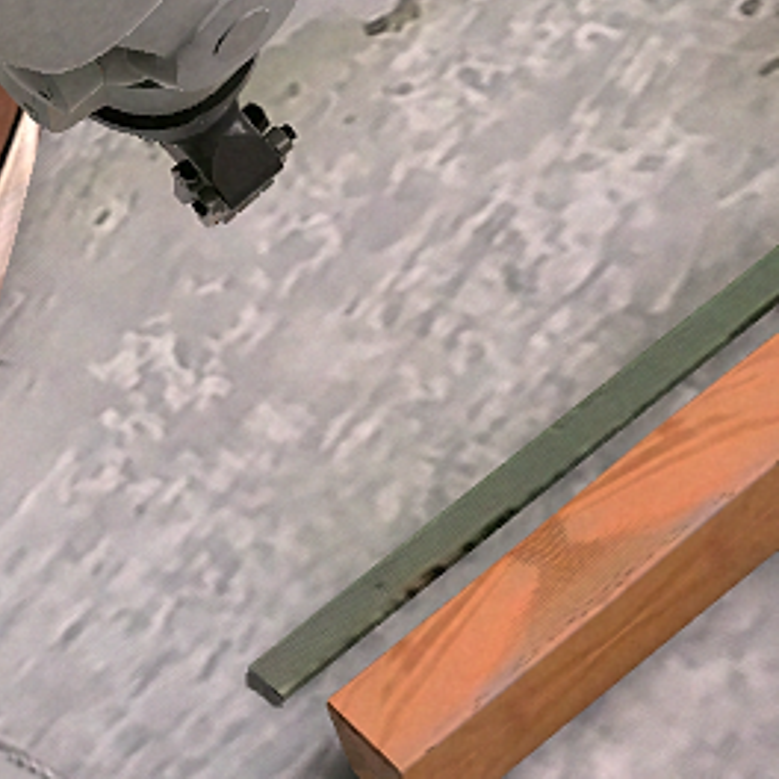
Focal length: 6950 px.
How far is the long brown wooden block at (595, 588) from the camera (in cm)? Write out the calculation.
Real size ≈ 6.2 cm
Edge pixels: (543, 525), (650, 654)
Apparent size = √((650 − 543)² + (654 − 525)²) = 168 px
Depth = focal length × real size / apparent size = 6950 × 6.2 / 168 = 256.5 cm
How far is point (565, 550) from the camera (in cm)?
249.0
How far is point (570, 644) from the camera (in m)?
2.473
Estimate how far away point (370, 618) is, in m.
2.548
